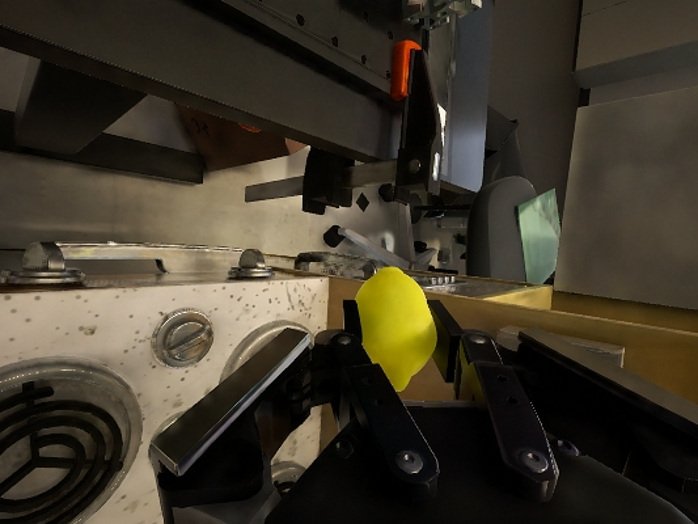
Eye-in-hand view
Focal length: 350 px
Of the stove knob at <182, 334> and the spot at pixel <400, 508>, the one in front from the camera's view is the spot at pixel <400, 508>.
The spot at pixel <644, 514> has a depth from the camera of 6.8 centimetres.
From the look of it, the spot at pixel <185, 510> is 7.1 centimetres from the camera.
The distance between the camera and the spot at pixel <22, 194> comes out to 61.2 centimetres.
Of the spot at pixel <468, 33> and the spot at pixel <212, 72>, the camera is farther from the spot at pixel <468, 33>.
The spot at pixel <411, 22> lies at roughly 24.6 centimetres from the camera.
